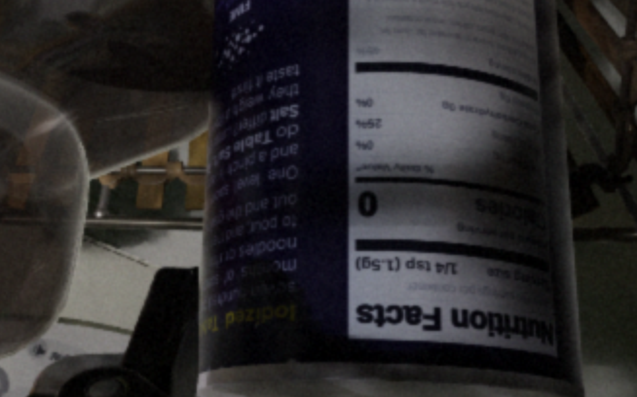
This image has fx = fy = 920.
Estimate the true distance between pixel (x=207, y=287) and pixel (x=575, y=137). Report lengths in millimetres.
about 205mm
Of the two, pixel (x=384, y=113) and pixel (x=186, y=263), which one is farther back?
pixel (x=186, y=263)
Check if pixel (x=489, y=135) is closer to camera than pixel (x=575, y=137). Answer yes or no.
yes
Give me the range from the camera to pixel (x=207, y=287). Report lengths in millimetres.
about 197mm
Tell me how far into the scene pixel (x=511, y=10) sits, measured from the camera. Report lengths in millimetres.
about 197mm
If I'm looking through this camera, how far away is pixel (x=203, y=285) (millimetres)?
about 201mm
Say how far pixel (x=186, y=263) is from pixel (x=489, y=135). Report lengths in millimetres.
about 278mm
